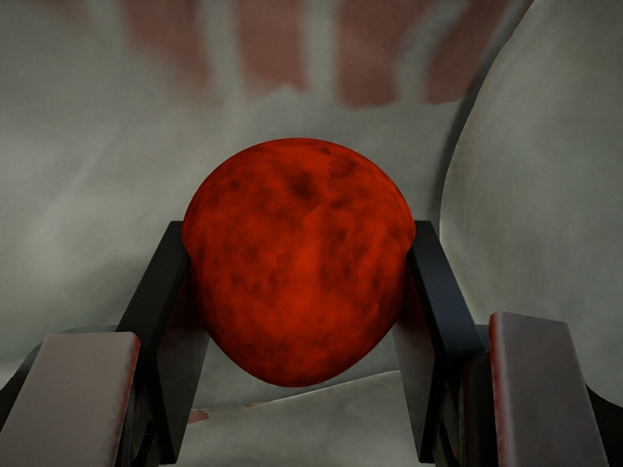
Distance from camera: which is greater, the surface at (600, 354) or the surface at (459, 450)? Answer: the surface at (600, 354)
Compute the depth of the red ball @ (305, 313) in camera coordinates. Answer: about 2.9 inches
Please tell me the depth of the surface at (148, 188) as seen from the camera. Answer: about 6.0 inches
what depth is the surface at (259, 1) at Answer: about 5.8 inches
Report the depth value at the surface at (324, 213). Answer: about 3.1 inches
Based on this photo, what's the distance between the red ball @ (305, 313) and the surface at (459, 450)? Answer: about 1.0 inches
